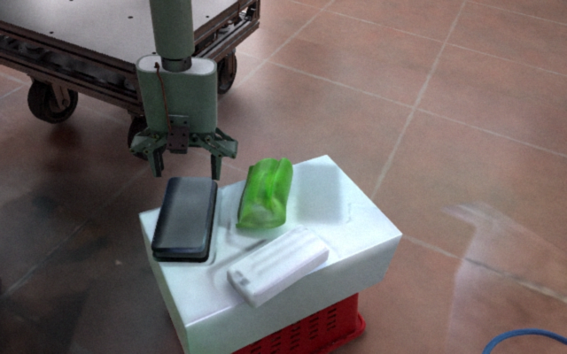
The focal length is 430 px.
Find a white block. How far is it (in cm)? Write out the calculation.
Position in the image: (266, 265)
Opposite edges: (236, 291), (317, 238)
Span in pixels = sqrt((317 - 236)^2 + (291 - 238)^2) = 97 px
True span: about 13.7 cm
Distance = focal length * true span / span in pixels = 430 * 13.7 / 97 = 60.7 cm
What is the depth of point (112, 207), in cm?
110.7
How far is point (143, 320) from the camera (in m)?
0.895
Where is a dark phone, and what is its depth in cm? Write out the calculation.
Position in the image: (190, 214)
Opposite edges: (159, 211), (208, 218)
Span in pixels = sqrt((208 - 159)^2 + (218 - 211)^2) = 49 px
True span: about 7.6 cm
Distance = focal length * true span / span in pixels = 430 * 7.6 / 49 = 66.7 cm
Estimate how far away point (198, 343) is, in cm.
58.0
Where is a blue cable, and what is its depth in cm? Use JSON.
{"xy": [510, 334], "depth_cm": 91.9}
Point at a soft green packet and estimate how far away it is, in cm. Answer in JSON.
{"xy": [266, 193], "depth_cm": 65.2}
